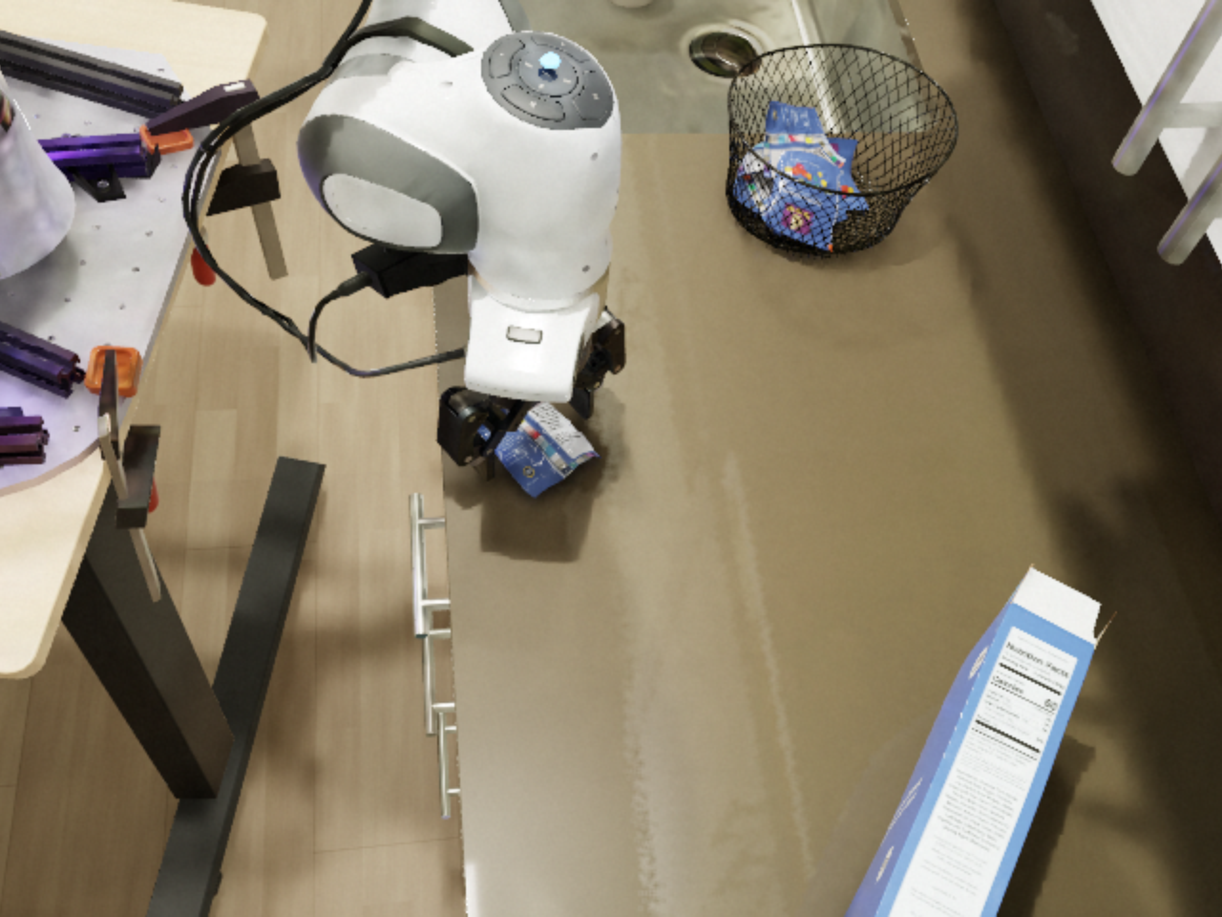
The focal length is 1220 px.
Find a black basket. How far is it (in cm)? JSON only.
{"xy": [802, 247], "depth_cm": 106.5}
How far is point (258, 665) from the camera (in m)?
1.671
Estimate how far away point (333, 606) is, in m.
1.813
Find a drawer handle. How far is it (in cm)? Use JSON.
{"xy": [419, 518], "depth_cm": 101.0}
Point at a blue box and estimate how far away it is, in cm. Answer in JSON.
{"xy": [978, 746], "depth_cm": 65.5}
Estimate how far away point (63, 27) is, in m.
1.124
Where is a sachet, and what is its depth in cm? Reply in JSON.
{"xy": [778, 140], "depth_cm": 105.7}
